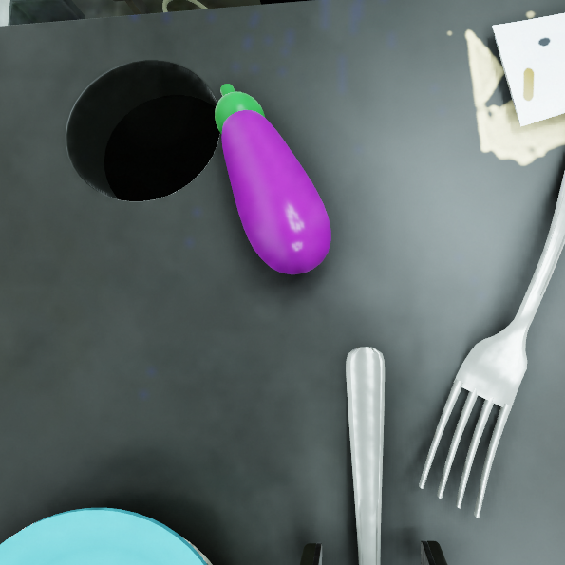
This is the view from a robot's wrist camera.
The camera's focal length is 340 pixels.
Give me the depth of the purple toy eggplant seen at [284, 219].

About 12.0 cm from the camera.

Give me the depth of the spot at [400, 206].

About 14.5 cm from the camera.

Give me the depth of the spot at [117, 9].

About 116.1 cm from the camera.

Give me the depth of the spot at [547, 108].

About 12.9 cm from the camera.

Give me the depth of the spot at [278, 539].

About 13.7 cm from the camera.

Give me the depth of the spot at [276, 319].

About 15.0 cm from the camera.

